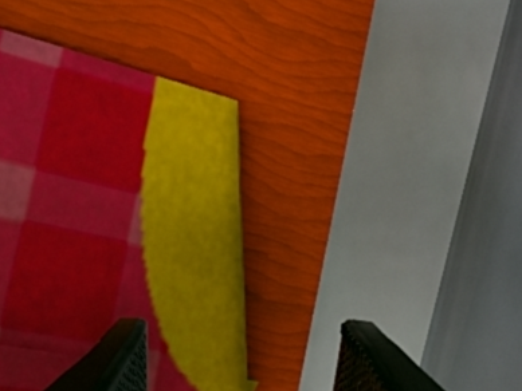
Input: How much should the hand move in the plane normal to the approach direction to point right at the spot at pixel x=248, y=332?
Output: Right by 0.1 cm, down by 2.6 cm.
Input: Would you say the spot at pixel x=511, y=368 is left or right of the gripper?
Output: Right.
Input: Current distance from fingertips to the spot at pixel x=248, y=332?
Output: 5.3 cm.
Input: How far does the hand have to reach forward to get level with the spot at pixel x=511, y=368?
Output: 10.4 cm.
